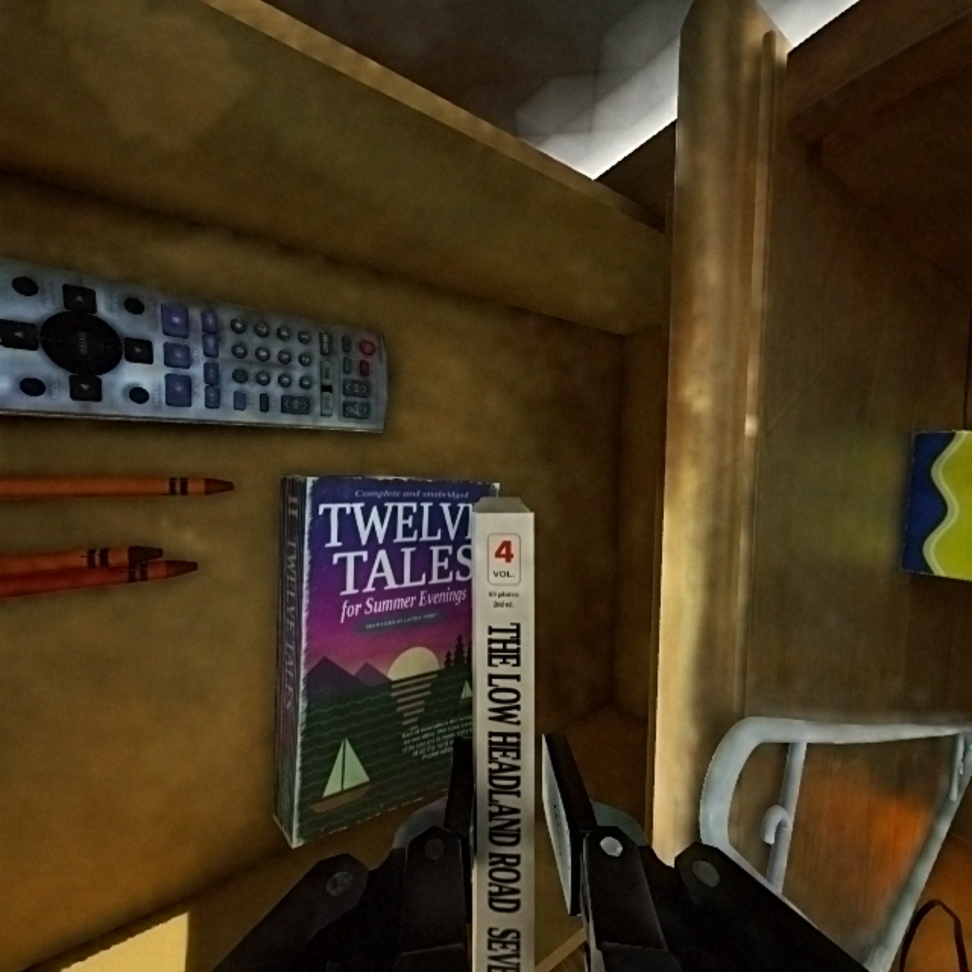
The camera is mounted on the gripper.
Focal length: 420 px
Which way, and how far, should the hand shift sideways to be centered on the reddish-orange crayon seen at <67, 580>? No need to be exact.

left: 7 inches

Which one's nearer to the gripper jaws — pixel <898, 363> or the orange crayon seen at <126, 558>?

the orange crayon seen at <126, 558>

Up or down, in the image from the gripper's camera, to point the fingers at the reddish-orange crayon seen at <67, 580>?

up

tcp to the reddish-orange crayon seen at <67, 580> along the approach axis, how far
No need to be exact.

1 inch

